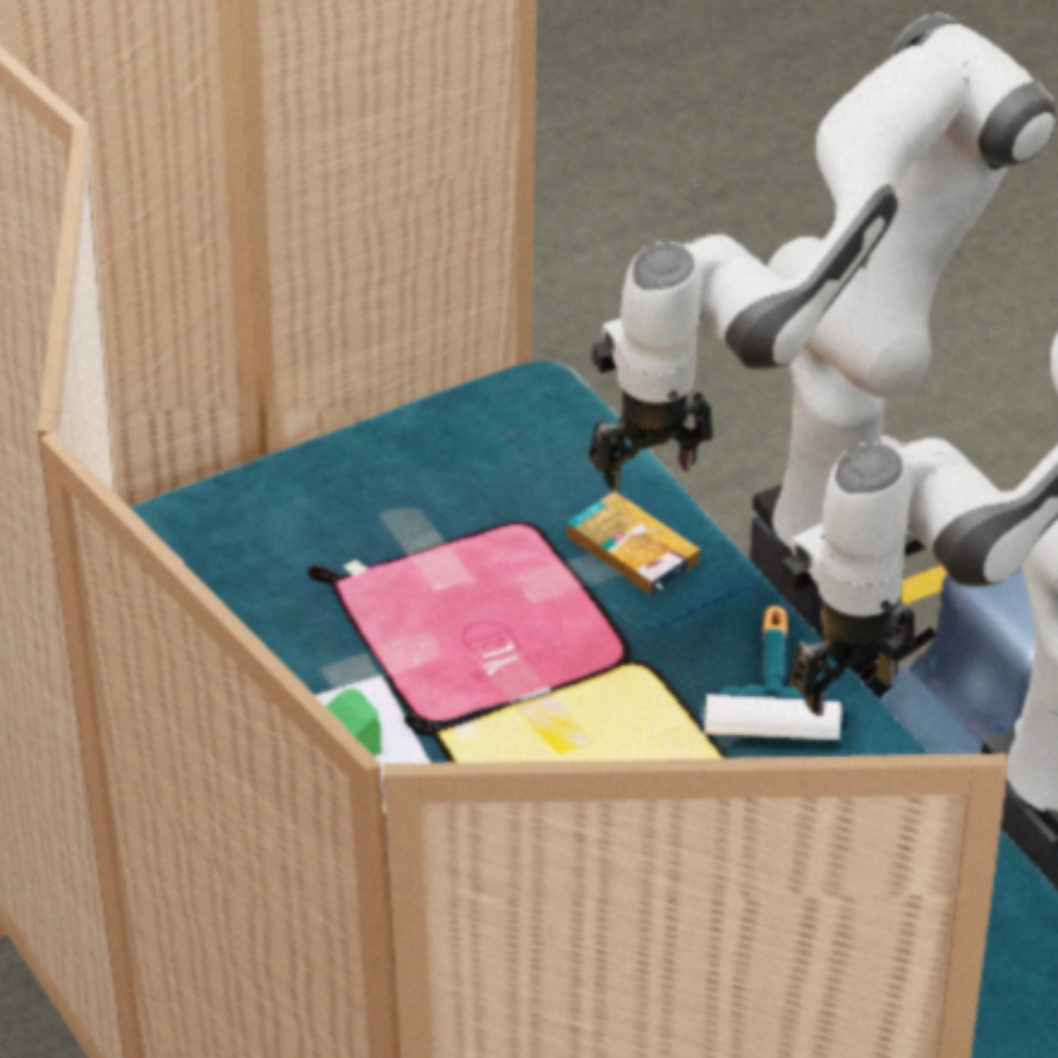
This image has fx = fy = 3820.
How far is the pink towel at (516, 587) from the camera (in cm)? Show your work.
Physical size ≈ 33.0 cm
Endpoints: (359, 636), (603, 560)
Apparent size = √((603 - 359)² + (636 - 560)²) = 256 px
Depth = focal length × physical size / apparent size = 3820 × 33.0 / 256 = 492.4 cm
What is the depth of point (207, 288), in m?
4.796
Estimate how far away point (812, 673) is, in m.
4.072
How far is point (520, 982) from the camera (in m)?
3.325
